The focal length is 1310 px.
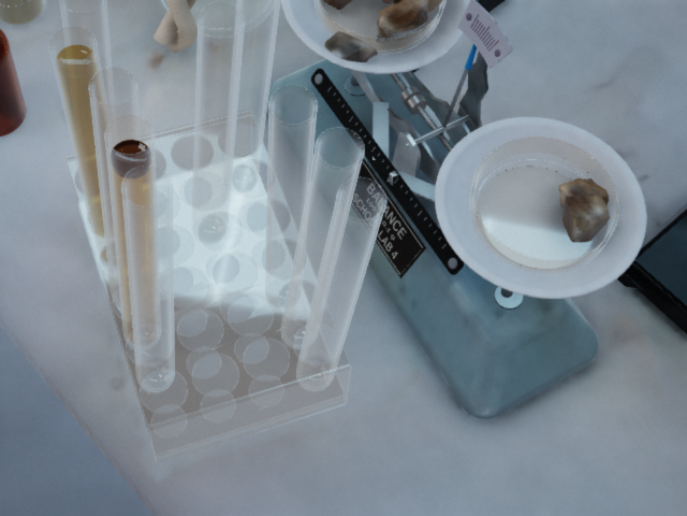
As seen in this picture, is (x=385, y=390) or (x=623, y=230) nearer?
(x=623, y=230)

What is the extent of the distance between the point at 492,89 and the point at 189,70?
15.3 centimetres

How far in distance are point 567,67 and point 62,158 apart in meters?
0.258

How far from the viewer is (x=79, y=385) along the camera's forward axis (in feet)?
1.878

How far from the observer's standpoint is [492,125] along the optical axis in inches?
20.61

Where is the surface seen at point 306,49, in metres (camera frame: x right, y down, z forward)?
(-0.019, -0.106, 0.666)

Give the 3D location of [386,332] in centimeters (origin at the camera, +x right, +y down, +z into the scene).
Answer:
(2.0, 3.4, 59.2)

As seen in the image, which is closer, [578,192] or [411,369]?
[578,192]

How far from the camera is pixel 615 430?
576mm

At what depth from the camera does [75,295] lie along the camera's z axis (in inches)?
23.35

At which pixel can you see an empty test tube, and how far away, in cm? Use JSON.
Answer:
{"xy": [146, 306], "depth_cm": 49.0}

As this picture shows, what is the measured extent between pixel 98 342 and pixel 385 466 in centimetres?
13.9

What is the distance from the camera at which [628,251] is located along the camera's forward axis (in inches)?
19.64

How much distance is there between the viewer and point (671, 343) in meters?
0.597

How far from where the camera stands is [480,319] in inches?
22.15

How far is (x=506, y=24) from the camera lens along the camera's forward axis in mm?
680

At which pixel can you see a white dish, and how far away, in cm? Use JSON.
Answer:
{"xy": [529, 194], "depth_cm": 51.8}

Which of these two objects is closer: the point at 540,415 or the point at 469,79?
the point at 469,79

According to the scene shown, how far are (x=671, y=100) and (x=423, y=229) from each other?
19.4 cm
